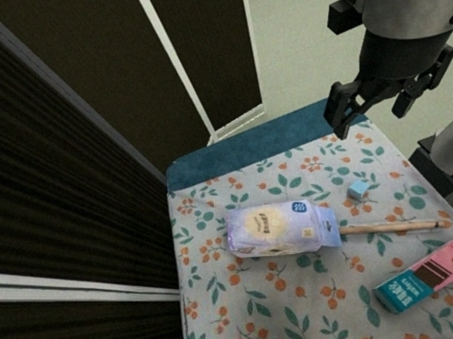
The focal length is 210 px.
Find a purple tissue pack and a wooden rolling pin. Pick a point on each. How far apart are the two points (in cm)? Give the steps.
Purple tissue pack: pixel (272, 233), depth ~ 50.5 cm
Wooden rolling pin: pixel (419, 224), depth ~ 49.5 cm
Gap across the image ~ 34.0 cm
Depth gap = 50.5 - 49.5 = 1.0 cm
Total distance = sqrt(gap across the image**2 + depth gap**2) = sqrt(34.0**2 + 1.0**2) = 34.0 cm
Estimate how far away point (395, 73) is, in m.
0.228
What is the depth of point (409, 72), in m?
0.225
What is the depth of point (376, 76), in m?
0.243
